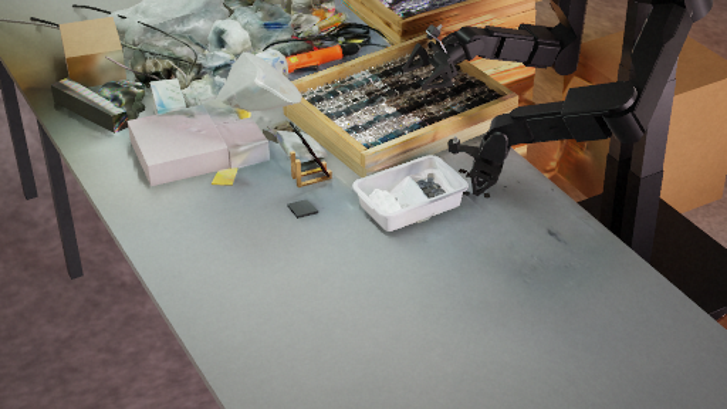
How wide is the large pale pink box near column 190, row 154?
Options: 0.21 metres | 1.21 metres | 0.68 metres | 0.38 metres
0.21 metres
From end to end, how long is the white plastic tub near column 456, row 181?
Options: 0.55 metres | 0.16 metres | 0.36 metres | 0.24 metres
0.24 metres
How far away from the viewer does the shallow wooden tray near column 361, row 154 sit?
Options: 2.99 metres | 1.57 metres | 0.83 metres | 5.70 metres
2.99 metres
